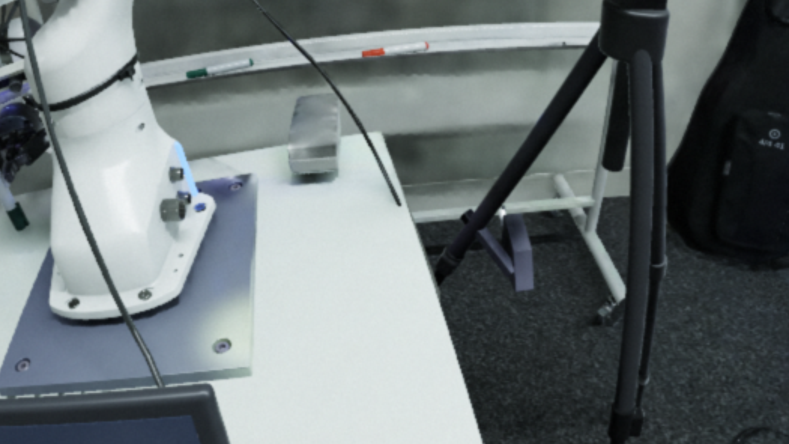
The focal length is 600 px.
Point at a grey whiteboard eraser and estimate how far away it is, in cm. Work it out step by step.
Pixel: (319, 131)
Opposite edges: (290, 133), (340, 133)
Size in pixels = 340 - 290 = 50 px
Real size ≈ 6.0 cm
Depth = focal length × real size / size in pixels = 600 × 6.0 / 50 = 72.0 cm
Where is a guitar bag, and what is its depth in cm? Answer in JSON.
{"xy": [759, 95], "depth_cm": 125.2}
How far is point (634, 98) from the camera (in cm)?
46.0
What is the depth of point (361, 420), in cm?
44.8
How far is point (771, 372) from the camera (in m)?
1.173
